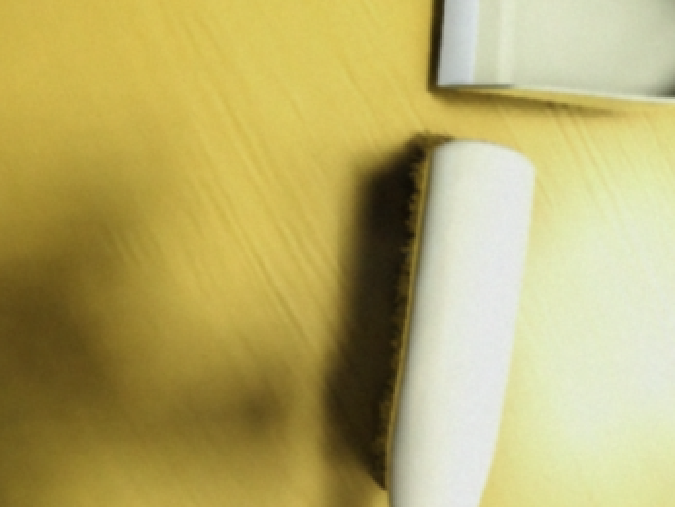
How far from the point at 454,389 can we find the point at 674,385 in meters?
0.133

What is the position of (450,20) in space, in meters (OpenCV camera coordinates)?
(0.047, -0.103, 0.207)

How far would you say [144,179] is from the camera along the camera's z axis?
225 mm

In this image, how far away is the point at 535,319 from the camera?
20.8 cm

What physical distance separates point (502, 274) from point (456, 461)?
0.061 m

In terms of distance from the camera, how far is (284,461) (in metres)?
0.214

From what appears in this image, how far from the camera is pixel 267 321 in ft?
0.712

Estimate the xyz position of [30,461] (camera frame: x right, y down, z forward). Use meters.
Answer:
(-0.166, 0.104, 0.225)

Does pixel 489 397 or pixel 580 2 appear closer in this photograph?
pixel 489 397

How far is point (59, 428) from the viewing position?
22.4 centimetres

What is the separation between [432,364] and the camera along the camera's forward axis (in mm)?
154

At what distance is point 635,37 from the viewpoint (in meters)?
0.204

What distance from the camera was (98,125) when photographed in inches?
8.99

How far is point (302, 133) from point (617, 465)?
0.687 ft

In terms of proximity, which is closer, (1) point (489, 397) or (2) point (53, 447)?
(1) point (489, 397)

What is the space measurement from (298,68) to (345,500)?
194 mm

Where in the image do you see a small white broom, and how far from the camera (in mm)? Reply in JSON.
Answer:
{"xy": [483, 202], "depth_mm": 154}

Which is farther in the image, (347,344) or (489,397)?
(347,344)
